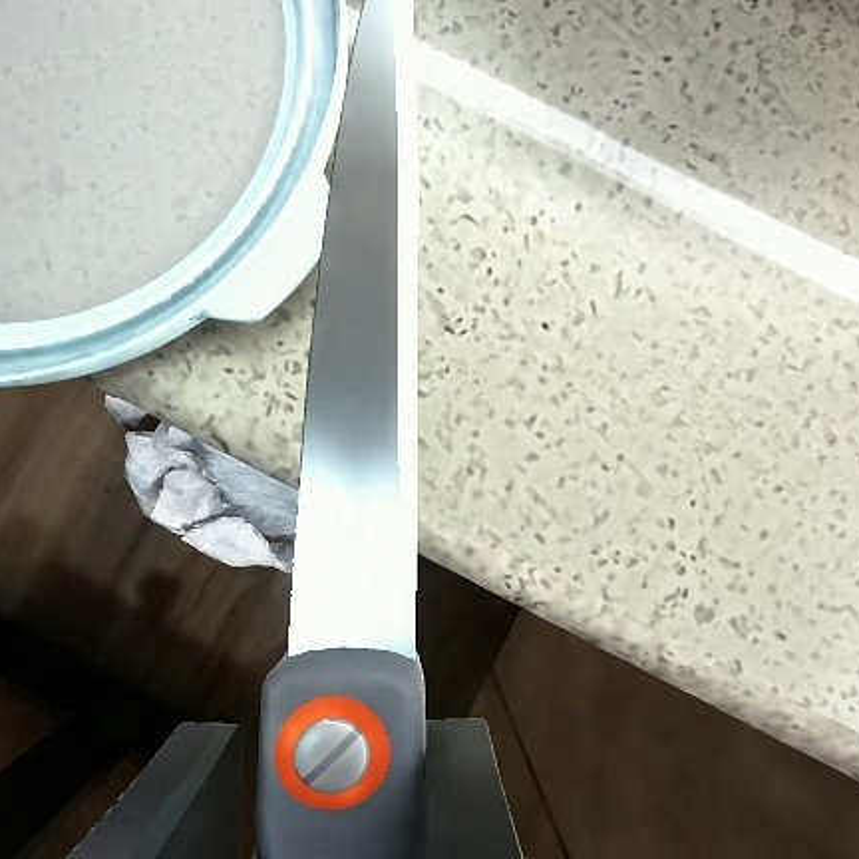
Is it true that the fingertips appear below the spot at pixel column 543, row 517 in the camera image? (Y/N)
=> Y
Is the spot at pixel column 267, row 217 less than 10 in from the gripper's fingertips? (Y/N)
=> Y
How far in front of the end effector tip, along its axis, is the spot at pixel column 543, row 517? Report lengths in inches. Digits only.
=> 3.8
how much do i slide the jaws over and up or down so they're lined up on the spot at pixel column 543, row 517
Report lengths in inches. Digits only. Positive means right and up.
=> +1.8, +1.1
